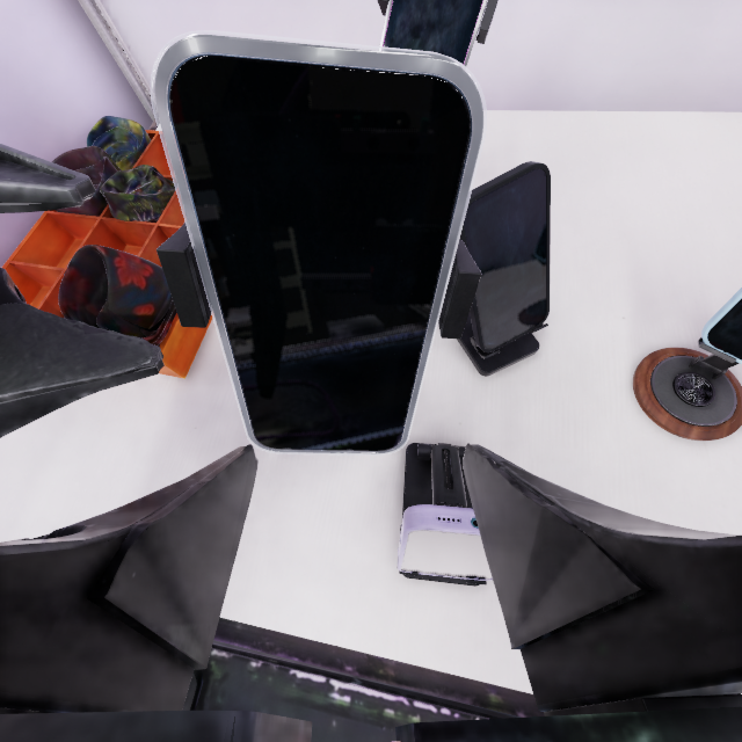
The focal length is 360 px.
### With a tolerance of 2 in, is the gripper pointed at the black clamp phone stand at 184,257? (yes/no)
no

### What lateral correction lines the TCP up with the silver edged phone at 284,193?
1.7 cm left

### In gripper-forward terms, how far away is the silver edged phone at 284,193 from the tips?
approximately 1.8 cm

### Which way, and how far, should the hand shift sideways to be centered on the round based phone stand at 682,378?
30.7 cm right

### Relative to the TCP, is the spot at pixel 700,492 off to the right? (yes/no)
yes

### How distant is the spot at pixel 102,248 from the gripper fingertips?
approximately 34.8 cm

